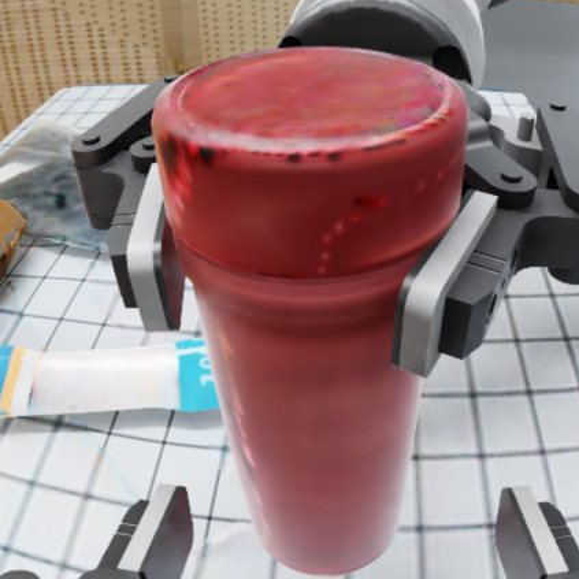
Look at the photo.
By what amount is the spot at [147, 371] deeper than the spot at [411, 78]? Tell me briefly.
Roughly 23.6 cm.

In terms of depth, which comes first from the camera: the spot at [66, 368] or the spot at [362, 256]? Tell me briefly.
Looks like the spot at [362, 256].

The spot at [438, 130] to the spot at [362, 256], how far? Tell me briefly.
It's about 2.4 cm.

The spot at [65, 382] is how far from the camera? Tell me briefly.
33.6 cm.

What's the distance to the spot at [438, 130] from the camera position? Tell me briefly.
It's 8.6 cm away.

